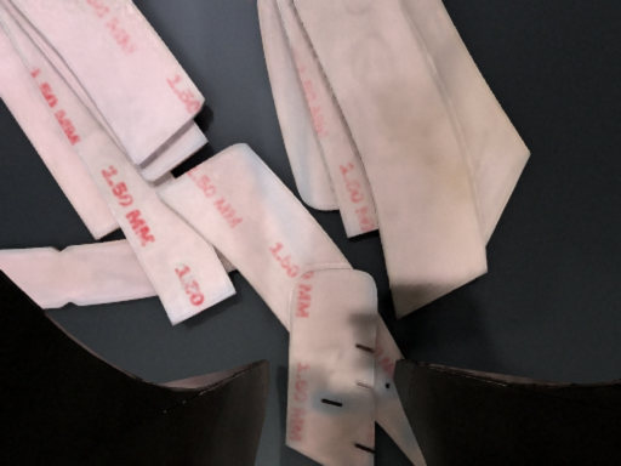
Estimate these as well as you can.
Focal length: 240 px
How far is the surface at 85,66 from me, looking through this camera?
Around 0.103m.

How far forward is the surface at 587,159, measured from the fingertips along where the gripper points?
Around 0.040m.

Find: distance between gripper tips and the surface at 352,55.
Around 0.128m.

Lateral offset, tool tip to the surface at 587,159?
0.124m right.

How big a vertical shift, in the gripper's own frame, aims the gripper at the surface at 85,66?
0.117m up.

